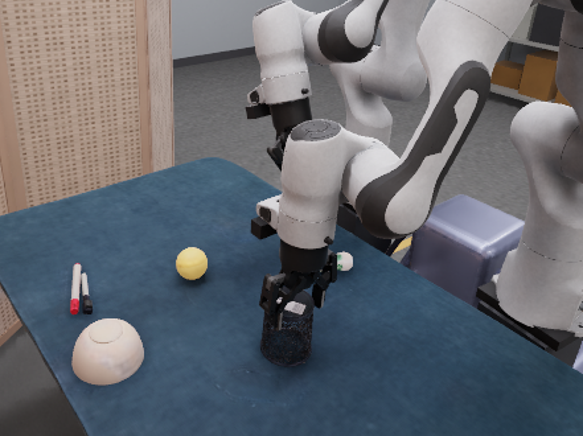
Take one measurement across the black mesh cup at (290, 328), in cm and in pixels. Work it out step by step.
True span ≈ 8.0 cm
Edge pixels: (263, 327), (311, 330)
Span in pixels = √((311 − 263)² + (330 − 327)²) = 48 px
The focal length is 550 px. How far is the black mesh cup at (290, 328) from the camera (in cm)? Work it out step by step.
Depth = focal length × true span / span in pixels = 550 × 8.0 / 48 = 91.7 cm
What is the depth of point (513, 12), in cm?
71.0
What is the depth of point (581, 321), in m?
1.014
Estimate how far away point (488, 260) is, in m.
1.217
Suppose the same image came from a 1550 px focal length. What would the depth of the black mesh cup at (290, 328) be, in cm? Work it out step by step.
Depth = focal length × true span / span in pixels = 1550 × 8.0 / 48 = 258.3 cm
